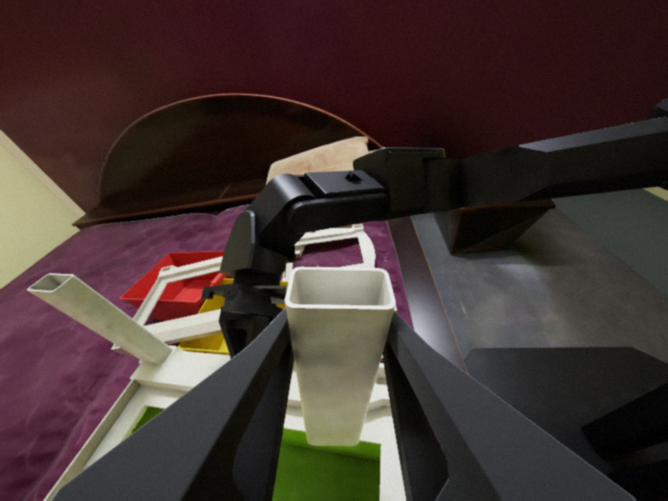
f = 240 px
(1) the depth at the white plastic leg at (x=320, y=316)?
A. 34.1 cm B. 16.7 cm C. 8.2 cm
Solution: C. 8.2 cm
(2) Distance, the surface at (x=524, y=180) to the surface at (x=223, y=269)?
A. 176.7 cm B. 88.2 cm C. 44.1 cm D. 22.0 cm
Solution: C. 44.1 cm
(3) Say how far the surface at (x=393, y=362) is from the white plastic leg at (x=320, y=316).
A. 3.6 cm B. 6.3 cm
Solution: A. 3.6 cm
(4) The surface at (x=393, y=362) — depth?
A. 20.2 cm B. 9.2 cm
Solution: B. 9.2 cm
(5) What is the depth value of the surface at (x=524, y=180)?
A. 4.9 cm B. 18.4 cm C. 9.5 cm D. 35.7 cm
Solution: D. 35.7 cm
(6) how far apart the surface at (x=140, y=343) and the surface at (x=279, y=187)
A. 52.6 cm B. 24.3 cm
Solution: B. 24.3 cm
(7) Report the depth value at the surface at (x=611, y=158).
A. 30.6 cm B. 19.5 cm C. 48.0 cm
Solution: A. 30.6 cm
